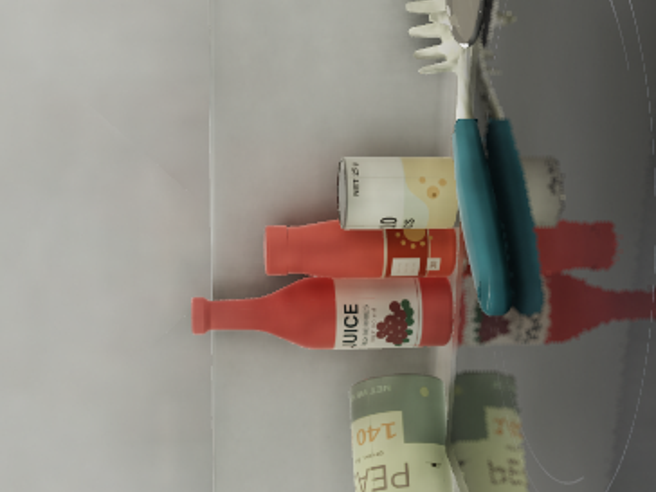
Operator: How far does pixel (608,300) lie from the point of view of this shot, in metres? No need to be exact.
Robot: It's about 0.33 m away.
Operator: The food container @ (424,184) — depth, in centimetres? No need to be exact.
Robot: Estimated at 52 cm.
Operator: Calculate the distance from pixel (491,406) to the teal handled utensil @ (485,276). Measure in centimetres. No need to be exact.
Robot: It's about 6 cm.
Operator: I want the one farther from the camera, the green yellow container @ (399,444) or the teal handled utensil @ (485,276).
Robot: My answer is the green yellow container.
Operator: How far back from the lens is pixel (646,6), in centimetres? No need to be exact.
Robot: Its depth is about 30 cm.
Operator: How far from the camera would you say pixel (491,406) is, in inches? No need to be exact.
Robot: Maybe 18 in.
